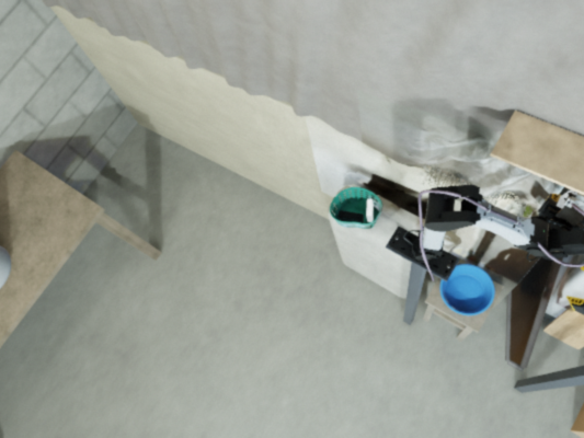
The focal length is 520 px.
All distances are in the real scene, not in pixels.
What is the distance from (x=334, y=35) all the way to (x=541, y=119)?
1.886 ft

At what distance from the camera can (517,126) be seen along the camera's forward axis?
1.292 m

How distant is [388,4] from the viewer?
1162mm

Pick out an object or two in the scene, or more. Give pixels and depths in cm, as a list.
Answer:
- blue basin (462, 299): 226.1 cm

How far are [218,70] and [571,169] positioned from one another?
1338mm

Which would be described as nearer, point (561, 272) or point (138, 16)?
point (138, 16)

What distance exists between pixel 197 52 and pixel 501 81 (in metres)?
1.189

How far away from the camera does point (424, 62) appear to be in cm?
126.9

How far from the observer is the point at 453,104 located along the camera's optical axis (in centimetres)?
140.4

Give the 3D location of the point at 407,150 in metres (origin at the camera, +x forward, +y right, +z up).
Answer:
(1.713, 0.379, 0.226)

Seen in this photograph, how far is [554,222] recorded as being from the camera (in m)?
1.280

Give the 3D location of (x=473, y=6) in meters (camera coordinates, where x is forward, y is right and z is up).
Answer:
(1.025, 0.358, 0.420)

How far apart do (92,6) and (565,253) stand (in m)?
1.946

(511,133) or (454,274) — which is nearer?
(511,133)

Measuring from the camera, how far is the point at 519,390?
254.3cm

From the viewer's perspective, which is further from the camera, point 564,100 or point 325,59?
point 325,59

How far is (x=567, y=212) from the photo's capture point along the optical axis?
1.320 m

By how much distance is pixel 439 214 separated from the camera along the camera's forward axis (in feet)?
3.978
